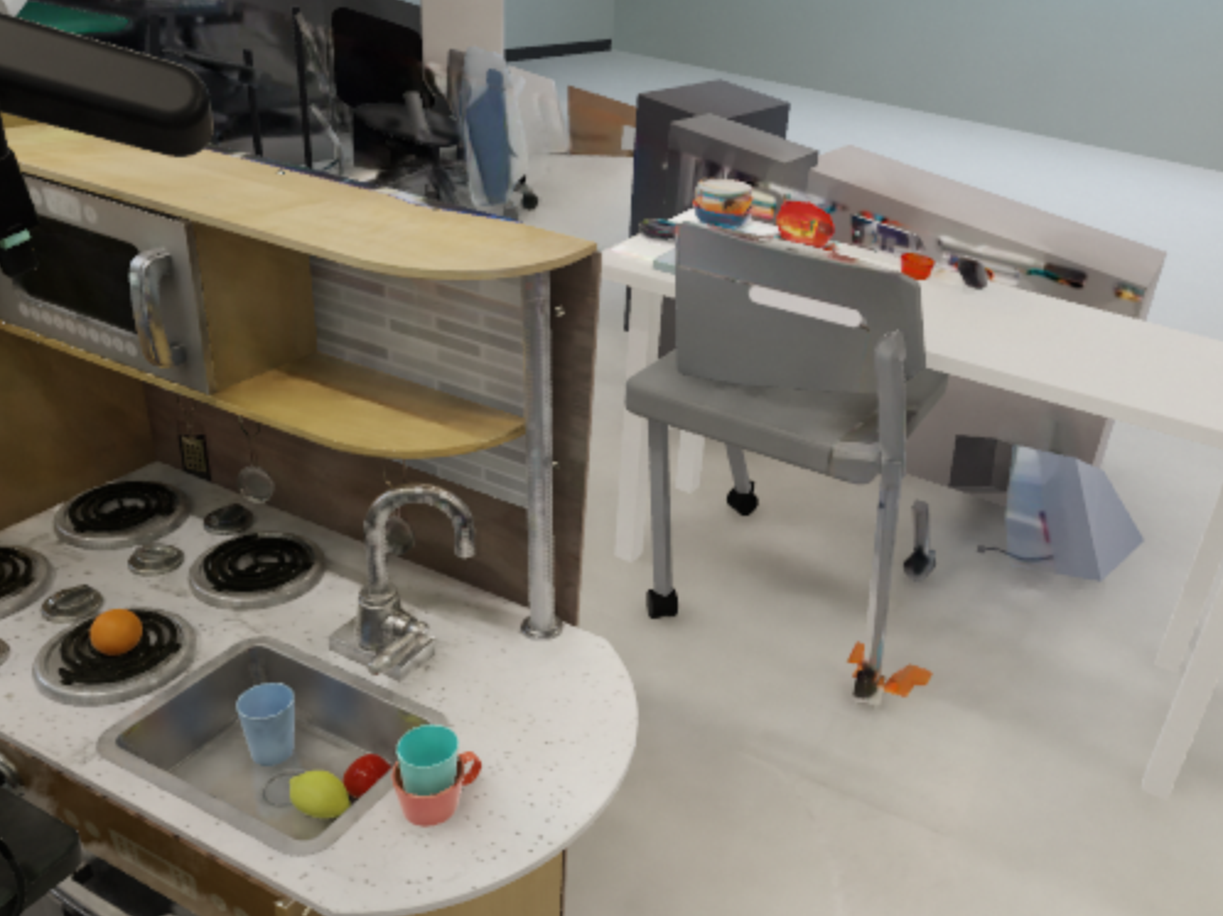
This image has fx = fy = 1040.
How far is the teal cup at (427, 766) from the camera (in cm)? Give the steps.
Real size ~ 5.7 cm
Edge pixels: (427, 725), (427, 795)
Size in the image = 795 - 725 = 70 px
Depth = focal length * real size / size in the image = 1040 * 5.7 / 70 = 84.7 cm
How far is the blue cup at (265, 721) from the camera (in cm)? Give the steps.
Real size ~ 7.7 cm
Edge pixels: (265, 682), (265, 765)
Size in the image = 765 - 682 = 83 px
Depth = focal length * real size / size in the image = 1040 * 7.7 / 83 = 96.5 cm
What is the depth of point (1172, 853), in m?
1.663
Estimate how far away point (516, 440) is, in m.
1.005
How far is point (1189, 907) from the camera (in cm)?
157.3
